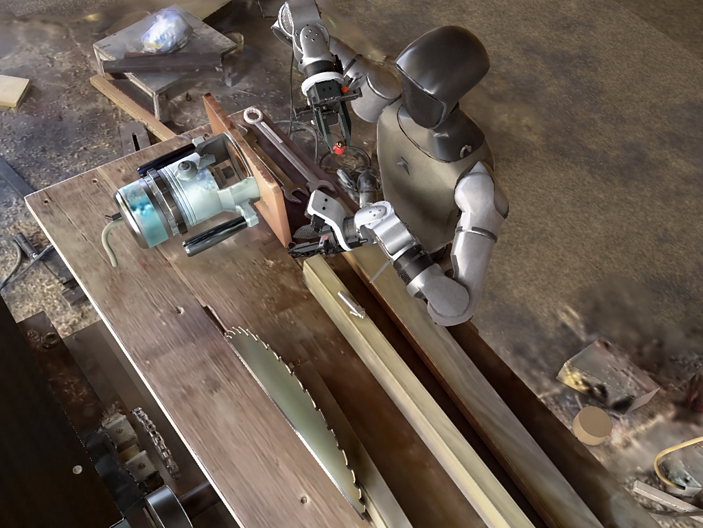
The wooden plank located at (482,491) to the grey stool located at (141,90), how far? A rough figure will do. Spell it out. Seven feet
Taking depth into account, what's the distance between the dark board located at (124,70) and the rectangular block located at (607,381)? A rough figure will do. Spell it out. Six feet
